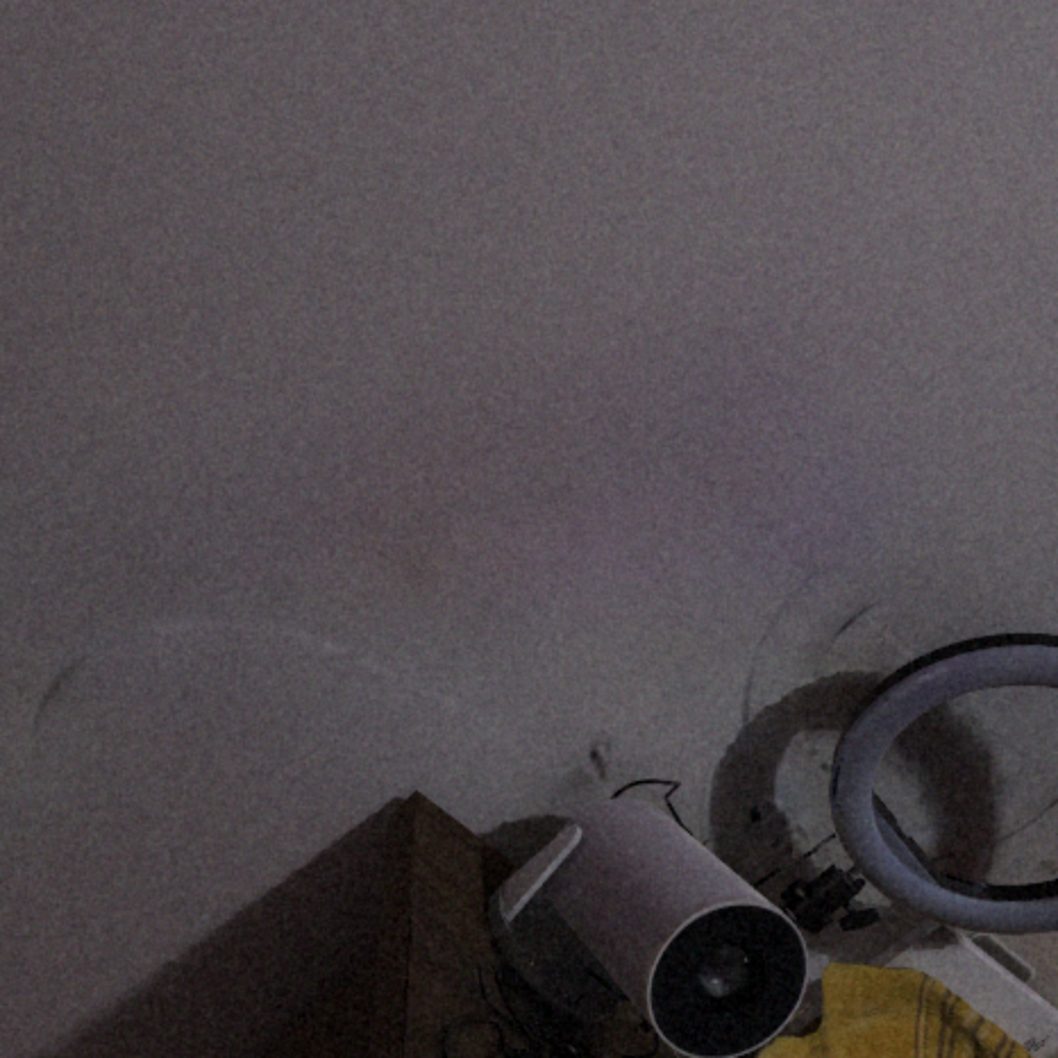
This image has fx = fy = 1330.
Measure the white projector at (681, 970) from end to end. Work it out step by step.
Real size ~ 19.0 cm
Endpoints: (538, 851), (766, 1041)
Apparent size = sqrt((766 - 538)**2 + (1041 - 851)**2) = 297 px
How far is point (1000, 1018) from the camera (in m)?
0.99
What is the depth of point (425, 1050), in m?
0.73
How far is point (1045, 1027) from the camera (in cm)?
99.9
